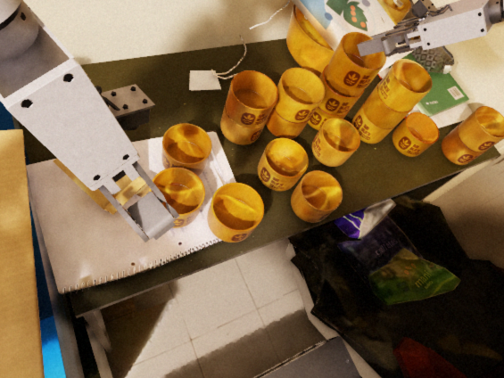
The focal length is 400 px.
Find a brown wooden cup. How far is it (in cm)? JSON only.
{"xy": [188, 148], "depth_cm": 72.2}
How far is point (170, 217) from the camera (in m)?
0.31
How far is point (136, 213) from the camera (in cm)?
31.1
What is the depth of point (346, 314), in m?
0.99
